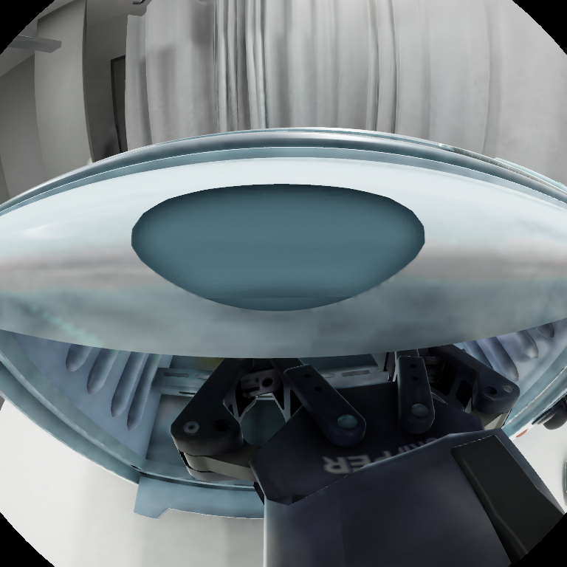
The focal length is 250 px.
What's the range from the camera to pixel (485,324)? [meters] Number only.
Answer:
0.020
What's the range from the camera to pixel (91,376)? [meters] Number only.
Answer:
0.089
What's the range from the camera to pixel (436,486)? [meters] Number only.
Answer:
0.026
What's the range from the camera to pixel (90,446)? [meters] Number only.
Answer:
0.081
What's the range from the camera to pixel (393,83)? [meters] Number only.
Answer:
0.958
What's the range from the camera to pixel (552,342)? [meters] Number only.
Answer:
0.079
